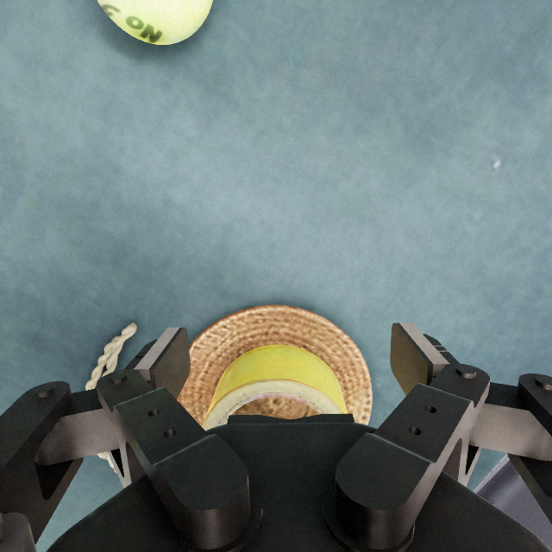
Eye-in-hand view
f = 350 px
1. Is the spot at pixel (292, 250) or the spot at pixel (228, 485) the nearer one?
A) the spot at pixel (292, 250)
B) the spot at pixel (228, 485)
B
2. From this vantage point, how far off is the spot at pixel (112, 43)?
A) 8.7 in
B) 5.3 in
A
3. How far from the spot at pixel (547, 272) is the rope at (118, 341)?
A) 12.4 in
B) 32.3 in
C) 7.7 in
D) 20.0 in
A
